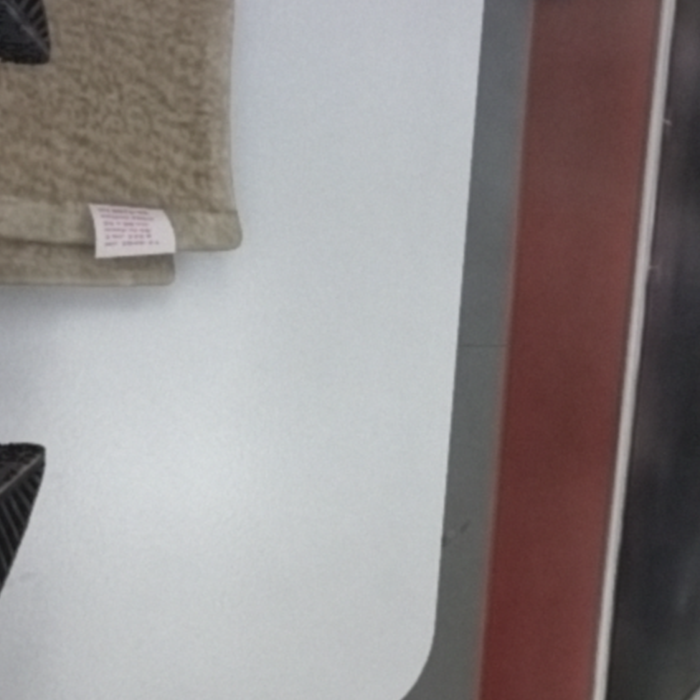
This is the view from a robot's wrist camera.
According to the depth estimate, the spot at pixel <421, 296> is 427 millimeters from the camera.
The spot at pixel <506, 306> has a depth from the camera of 2075 millimeters.
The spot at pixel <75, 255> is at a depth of 264 millimeters.
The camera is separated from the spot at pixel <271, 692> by 371 millimeters.
